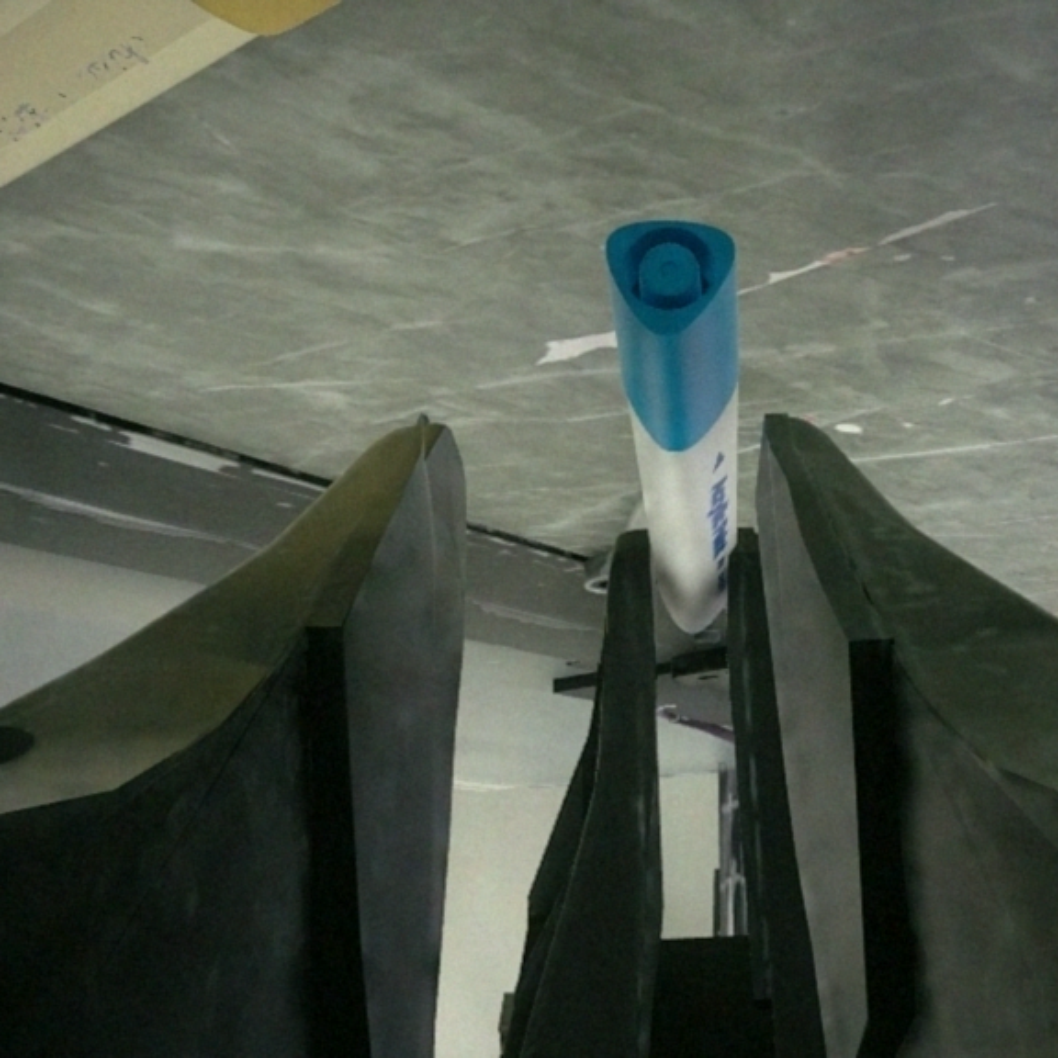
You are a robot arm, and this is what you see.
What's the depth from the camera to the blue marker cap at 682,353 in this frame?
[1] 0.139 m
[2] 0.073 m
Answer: 1
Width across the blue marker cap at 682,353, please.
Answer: 0.013 m
